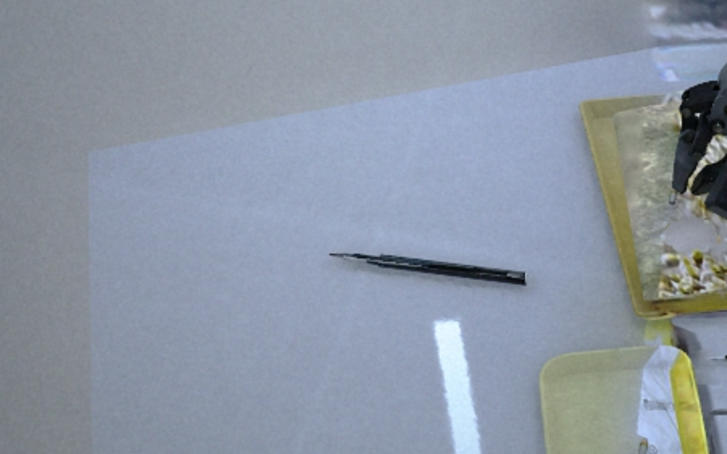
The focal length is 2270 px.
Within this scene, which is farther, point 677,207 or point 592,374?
point 677,207

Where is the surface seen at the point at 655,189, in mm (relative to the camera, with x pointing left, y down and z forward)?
(-223, -28, 1743)

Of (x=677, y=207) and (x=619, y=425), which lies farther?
(x=677, y=207)

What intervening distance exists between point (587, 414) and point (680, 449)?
0.227 feet

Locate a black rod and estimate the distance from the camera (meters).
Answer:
(512, 280), 1.667 meters

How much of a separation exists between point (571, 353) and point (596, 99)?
29.5 cm

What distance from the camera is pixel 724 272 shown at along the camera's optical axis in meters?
1.68

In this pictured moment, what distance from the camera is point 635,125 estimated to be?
5.929ft

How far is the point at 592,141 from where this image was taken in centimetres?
178.2

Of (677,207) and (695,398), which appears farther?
(677,207)

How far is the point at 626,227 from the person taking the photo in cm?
172.4

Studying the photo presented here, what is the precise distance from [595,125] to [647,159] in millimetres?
63

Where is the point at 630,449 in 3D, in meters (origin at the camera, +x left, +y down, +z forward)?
(-0.181, 0.151, 1.548)

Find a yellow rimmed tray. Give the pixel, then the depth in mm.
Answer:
[598, 142], 1800 mm

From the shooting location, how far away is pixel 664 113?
181.6cm

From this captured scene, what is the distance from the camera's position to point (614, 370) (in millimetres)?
1605

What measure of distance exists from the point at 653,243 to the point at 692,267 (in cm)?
3.7

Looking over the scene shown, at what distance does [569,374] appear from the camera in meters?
1.60

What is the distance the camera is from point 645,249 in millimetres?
1697
